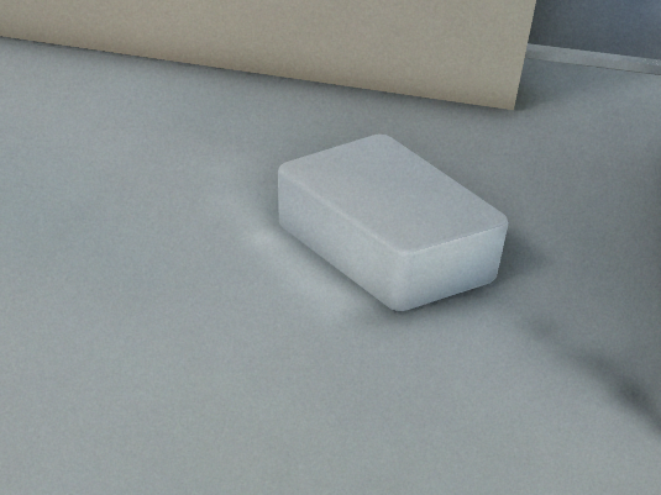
Work out how far the white block at <342, 189> is from the camera's viewpoint.
Approximately 14 cm
How far back from the lens is point <423, 27>?
Approximately 19 cm
Please report the distance between the lens and point <178, 43>.
Approximately 21 cm
